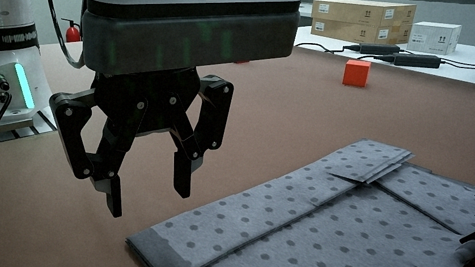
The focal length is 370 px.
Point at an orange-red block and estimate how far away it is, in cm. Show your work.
Position in the image: (354, 76)
Edges: (354, 86), (359, 60)
Size in pixels = √((359 − 354)² + (86 − 60)²) = 26 px
Real size ≈ 6.6 cm
Distance = focal length × real size ÷ size in pixels = 370 × 6.6 ÷ 26 = 93.9 cm
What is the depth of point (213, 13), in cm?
18.0
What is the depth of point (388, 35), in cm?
148.6
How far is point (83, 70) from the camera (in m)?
1.001
